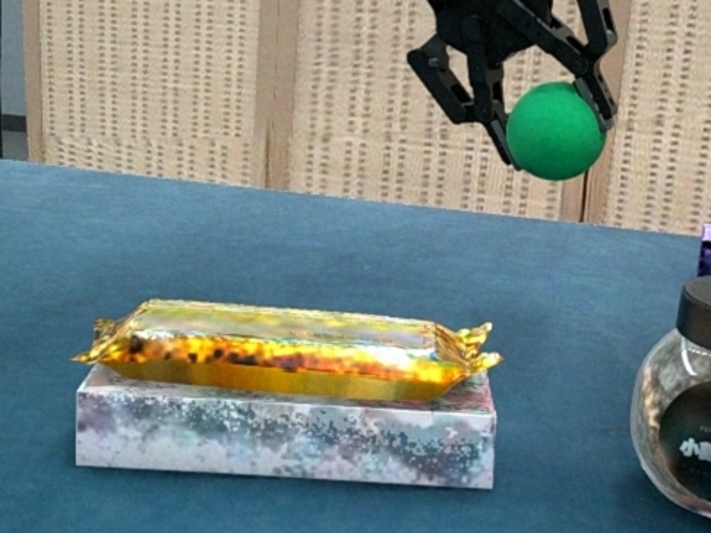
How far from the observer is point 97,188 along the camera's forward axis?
1.03m

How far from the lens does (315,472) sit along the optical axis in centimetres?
50.5

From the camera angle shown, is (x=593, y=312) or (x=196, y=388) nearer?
(x=196, y=388)

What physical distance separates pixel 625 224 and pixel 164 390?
1083 mm

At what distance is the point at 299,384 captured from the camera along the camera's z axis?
1.632 feet

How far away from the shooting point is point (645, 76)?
55.59 inches

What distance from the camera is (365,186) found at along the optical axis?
1.64 metres

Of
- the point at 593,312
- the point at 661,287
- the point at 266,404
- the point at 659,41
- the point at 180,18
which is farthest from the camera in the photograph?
the point at 180,18

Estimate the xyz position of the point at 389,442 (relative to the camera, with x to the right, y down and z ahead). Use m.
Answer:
(0.016, 0.083, 0.501)

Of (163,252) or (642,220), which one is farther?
(642,220)

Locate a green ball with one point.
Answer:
[552,122]

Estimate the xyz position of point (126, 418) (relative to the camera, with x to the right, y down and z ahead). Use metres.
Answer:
(-0.107, 0.071, 0.499)

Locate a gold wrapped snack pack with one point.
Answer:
(274, 360)

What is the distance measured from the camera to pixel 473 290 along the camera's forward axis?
79.9 centimetres

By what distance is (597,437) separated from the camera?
570mm

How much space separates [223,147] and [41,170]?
656 mm

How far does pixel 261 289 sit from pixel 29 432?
0.26 meters

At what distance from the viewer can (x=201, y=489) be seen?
0.49m

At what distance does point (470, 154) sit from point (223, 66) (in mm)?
432
